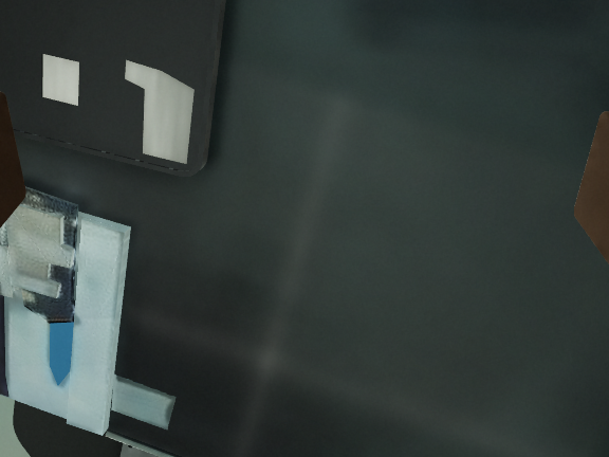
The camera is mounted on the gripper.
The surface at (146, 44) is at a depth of 9 inches.
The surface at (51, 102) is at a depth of 10 inches.
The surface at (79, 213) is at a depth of 11 inches.
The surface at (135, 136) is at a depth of 10 inches.
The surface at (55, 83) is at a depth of 10 inches.
